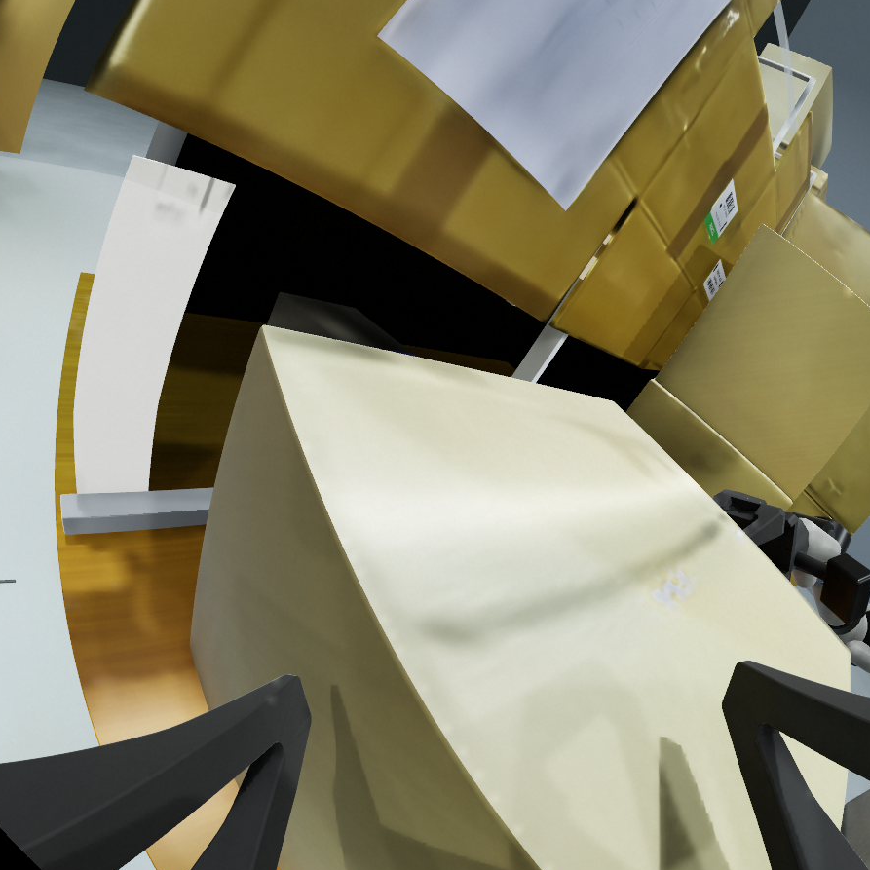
### How far are the fingers' ends from the white strip located at (121, 390)? Round it. Reply in plain English.
The separation between the fingertips and the white strip located at (121, 390) measures 29 cm.

### Would you need to slide right to line up with the metal rack located at (162, 514)?
no

### How would you describe where the point at (533, 278) is, relative to the fingers, on all three gripper axes? Round it. Reply in plain English.
Measured from the fingertips in the gripper frame, the point at (533, 278) lies 3 cm to the right, 12 cm up and 31 cm forward.

### Okay so which is closer to the fingers, the point at (255, 596) or the point at (544, 336)? Reply in plain English.
Comparing the point at (255, 596) with the point at (544, 336), the fingertips are nearer to the point at (255, 596).

